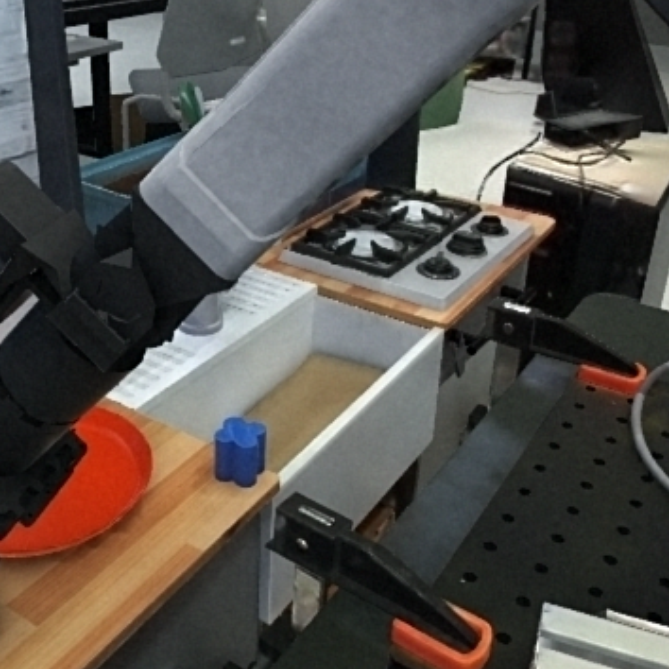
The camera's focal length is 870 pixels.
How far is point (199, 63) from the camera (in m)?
2.255
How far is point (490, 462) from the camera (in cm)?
50.9
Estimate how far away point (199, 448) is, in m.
0.737
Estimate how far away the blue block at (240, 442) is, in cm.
67.8
